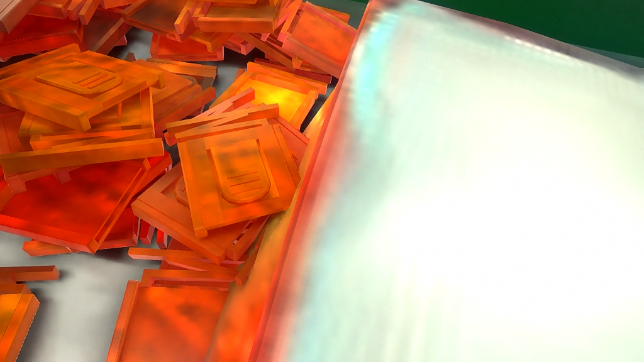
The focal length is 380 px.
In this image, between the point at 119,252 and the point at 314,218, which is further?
the point at 119,252

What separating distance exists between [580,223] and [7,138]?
0.475 feet

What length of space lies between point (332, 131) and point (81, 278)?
8.0 centimetres

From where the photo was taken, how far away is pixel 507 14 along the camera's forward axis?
21.7 centimetres

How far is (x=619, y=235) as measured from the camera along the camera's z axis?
0.10m

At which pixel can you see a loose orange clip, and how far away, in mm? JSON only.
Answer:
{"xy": [51, 88], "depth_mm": 96}

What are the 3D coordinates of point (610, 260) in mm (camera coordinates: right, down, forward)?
(71, 20, 95)

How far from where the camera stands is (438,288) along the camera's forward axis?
0.08 m

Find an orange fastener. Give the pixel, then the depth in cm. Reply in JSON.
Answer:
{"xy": [182, 316], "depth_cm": 9.3}

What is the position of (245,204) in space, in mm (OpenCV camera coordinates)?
(-19, 6, 97)

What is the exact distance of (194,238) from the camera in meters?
0.10

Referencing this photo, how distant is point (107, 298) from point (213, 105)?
65mm

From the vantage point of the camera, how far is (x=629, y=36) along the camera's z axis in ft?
0.71

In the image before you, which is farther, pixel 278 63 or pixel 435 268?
pixel 278 63

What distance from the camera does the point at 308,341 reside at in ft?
0.20

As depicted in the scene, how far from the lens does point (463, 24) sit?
12.5 centimetres

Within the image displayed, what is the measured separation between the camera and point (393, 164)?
0.09 metres

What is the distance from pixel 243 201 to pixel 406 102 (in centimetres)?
4.9

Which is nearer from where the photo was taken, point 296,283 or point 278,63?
point 296,283
